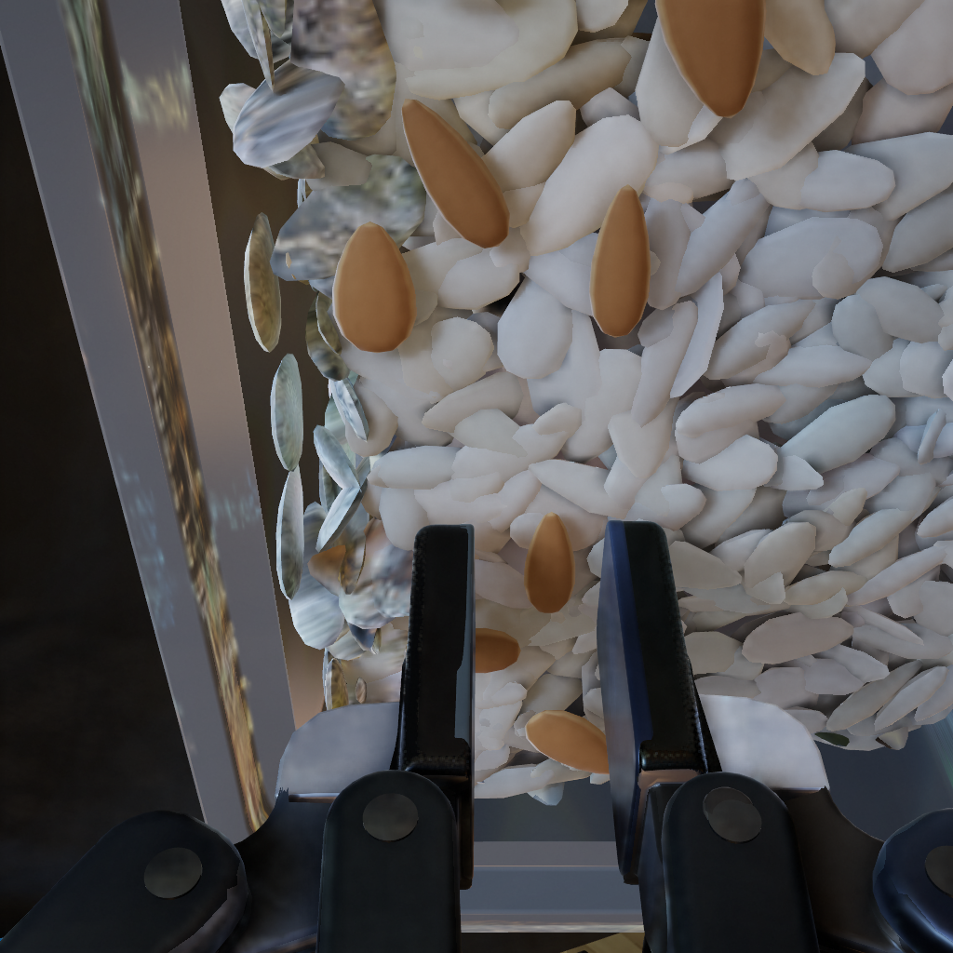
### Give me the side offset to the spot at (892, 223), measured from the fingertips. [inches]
Seen from the wrist camera, the spot at (892, 223) is offset from the fingertips by 1.5 in right.

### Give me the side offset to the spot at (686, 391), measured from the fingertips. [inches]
Seen from the wrist camera, the spot at (686, 391) is offset from the fingertips by 0.7 in right.

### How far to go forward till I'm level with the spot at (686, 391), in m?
Moving straight along its axis, the tool tip reaches the level of the spot at (686, 391) after 0.009 m.

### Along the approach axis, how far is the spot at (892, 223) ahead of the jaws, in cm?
In the gripper's forward direction, the gap from the tips to the spot at (892, 223) measures 1.0 cm.

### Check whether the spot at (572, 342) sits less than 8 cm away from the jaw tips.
Yes

